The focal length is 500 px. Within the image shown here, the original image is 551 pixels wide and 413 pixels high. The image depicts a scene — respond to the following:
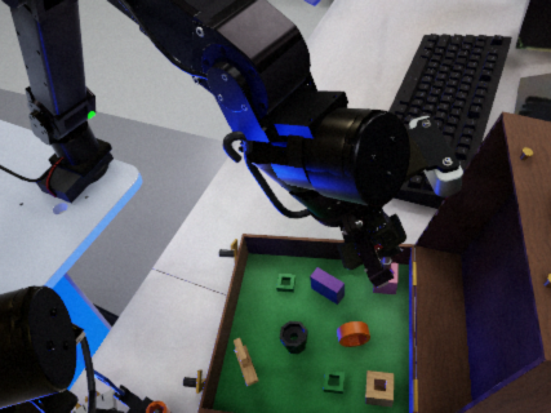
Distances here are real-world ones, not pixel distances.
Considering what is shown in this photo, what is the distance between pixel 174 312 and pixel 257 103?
33.9cm

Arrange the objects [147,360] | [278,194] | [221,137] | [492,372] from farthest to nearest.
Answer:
[221,137]
[278,194]
[147,360]
[492,372]

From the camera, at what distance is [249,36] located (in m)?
0.320

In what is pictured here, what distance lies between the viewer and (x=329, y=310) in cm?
56.6

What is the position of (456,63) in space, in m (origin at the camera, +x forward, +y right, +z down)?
(0.780, 0.280, -0.221)

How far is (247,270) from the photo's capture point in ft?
2.012

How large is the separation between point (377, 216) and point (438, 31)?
1.965ft

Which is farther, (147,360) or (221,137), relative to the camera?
(221,137)

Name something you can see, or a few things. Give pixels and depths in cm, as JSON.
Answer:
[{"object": "purple rectangular block", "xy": [333, 284], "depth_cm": 55.5}, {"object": "dark grey octagonal socket", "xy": [287, 328], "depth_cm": 53.5}]

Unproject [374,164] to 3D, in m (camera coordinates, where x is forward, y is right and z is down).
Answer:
(0.320, 0.063, -0.027)

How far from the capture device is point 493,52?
774 millimetres

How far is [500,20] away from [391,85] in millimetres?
262

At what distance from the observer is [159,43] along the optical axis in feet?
1.182

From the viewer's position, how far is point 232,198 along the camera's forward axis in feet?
2.294

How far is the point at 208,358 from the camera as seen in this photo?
554 mm

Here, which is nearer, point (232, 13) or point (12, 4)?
point (232, 13)

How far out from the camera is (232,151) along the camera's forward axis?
367mm

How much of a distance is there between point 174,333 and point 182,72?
181.0cm
